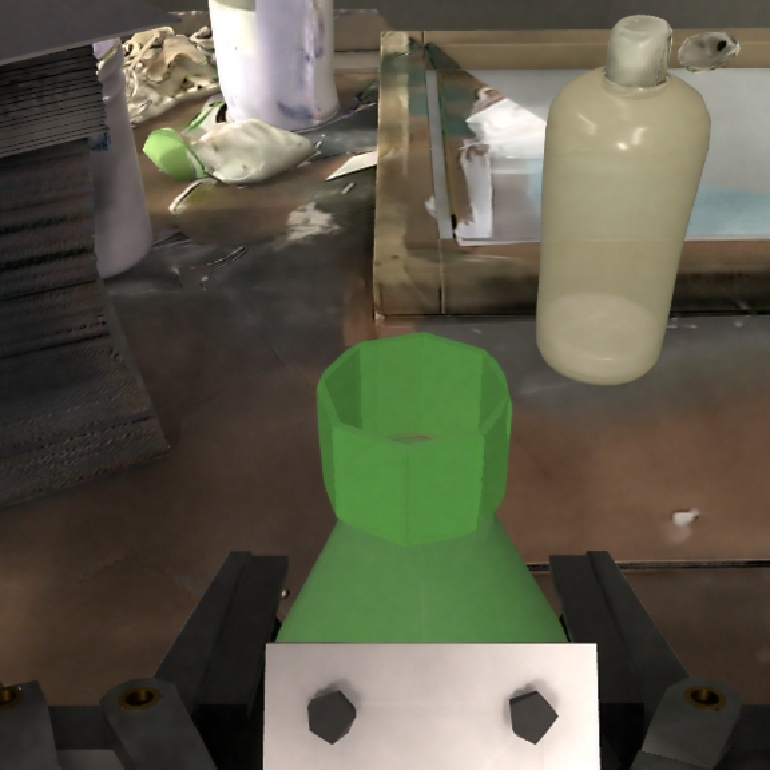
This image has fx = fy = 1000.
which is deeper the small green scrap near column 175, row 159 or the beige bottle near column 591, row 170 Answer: The small green scrap.
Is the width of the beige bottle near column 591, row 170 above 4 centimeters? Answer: Yes.
